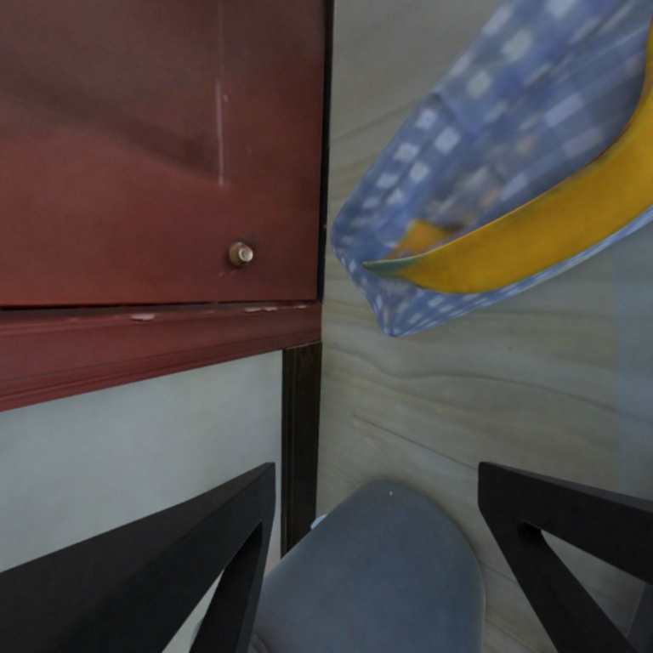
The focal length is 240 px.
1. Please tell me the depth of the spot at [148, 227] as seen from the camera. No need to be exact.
25 centimetres
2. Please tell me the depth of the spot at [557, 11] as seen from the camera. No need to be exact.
11 centimetres
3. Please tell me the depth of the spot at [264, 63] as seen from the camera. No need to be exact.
32 centimetres
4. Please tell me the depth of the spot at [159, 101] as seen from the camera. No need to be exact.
24 centimetres
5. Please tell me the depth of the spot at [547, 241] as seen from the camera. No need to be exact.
11 centimetres
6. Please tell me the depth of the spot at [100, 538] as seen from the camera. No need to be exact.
3 centimetres
